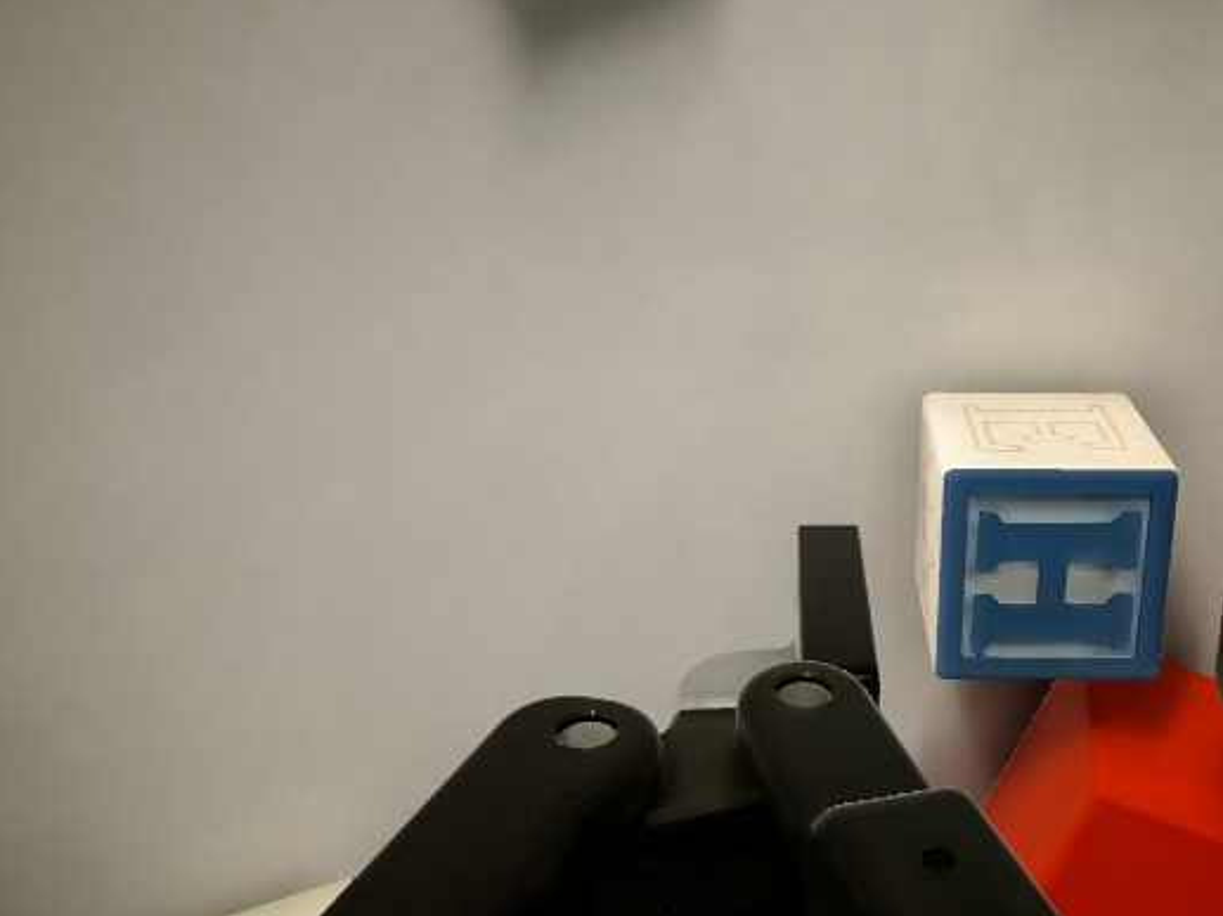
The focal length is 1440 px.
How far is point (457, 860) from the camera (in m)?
0.102
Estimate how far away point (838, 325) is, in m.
0.201
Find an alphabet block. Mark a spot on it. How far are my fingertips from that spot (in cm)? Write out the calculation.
Where the fingertips would meet: pixel (1036, 597), depth ≈ 17.4 cm
Alphabet block: pixel (999, 512), depth ≈ 17.8 cm
Forward = object depth - fingertip depth = 17.8 - 17.4 = 0.4 cm
Right of the fingertips ≈ -0.4 cm
Down from the fingertips ≈ -1.0 cm
Straight-line distance = sqrt(forward^2 + right^2 + down^2) = sqrt(0.4^2 + (-0.4)^2 + (-1.0)^2) = 1.1 cm
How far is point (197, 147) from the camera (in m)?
0.191
